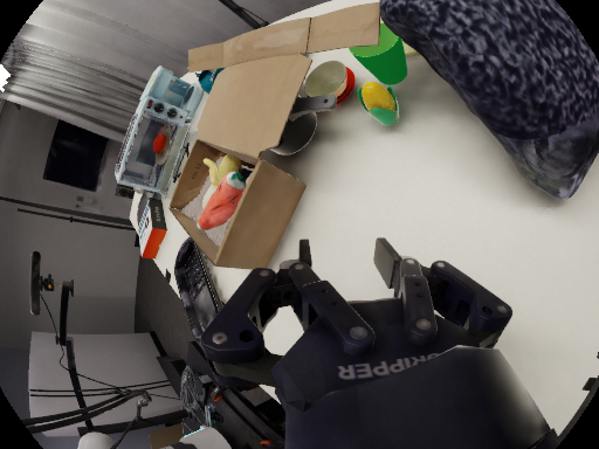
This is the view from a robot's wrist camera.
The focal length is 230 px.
- Looking at this photo, what's the depth of the surface at (323, 218)?
- 347 mm
- Tell me the distance from the camera to the small bowl seen at (325, 76).
- 361 mm
- How far is the brown cardboard box seen at (253, 94) from me, looking through this camera?
- 313 mm
- What distance separates the surface at (542, 241) from the camera?
- 160 mm
- Which is closer to the camera if you compare the surface at (500, 208) and the light blue toy oven seen at (162, 108)?
- the surface at (500, 208)
- Which one is closer up, the surface at (337, 145) or the surface at (473, 323)?
- the surface at (473, 323)
- Find the distance between the surface at (304, 302) and the camera.
- 104 mm
- Find the depth of the surface at (337, 218).
- 333 mm
